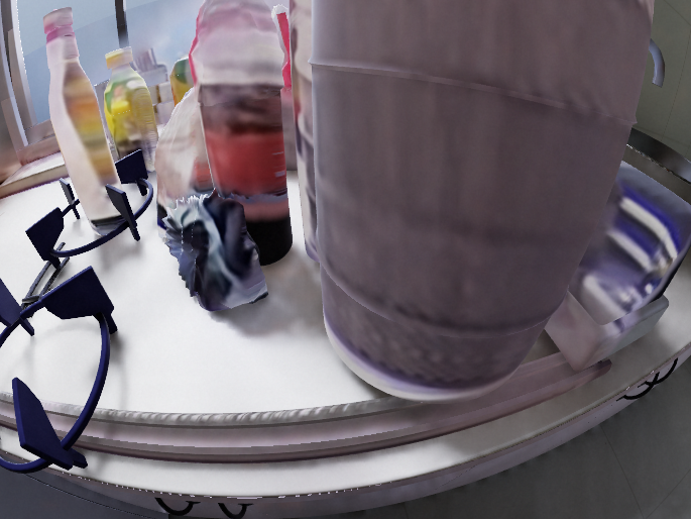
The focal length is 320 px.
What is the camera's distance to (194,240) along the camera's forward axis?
25.5 centimetres

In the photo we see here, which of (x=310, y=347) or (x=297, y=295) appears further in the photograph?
(x=297, y=295)

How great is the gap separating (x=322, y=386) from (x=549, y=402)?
0.177 meters

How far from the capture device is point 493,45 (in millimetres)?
70

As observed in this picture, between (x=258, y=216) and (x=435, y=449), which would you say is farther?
(x=258, y=216)

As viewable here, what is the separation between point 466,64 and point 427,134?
27 millimetres

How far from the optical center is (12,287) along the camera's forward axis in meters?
0.271

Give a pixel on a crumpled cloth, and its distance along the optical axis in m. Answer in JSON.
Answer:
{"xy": [223, 285], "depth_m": 0.237}

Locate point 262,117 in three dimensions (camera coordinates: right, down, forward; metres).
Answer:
(-0.063, -0.106, 0.218)

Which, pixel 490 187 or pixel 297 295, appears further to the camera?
pixel 297 295

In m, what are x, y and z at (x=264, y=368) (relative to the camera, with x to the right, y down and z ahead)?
(-0.062, 0.082, 0.227)

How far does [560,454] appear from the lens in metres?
0.763

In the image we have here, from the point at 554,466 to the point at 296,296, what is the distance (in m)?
1.082

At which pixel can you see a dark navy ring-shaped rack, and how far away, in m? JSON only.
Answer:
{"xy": [44, 233], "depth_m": 0.269}

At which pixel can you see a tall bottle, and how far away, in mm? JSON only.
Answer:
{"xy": [79, 107], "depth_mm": 245}

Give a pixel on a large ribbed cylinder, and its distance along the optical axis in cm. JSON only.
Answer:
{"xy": [483, 205], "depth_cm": 10.2}

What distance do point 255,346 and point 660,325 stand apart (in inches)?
17.16

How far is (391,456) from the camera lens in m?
0.177

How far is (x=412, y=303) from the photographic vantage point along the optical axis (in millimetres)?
141

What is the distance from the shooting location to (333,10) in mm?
94

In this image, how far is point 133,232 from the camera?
331mm

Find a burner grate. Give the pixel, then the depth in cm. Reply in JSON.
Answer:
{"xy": [91, 299], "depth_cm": 20.9}
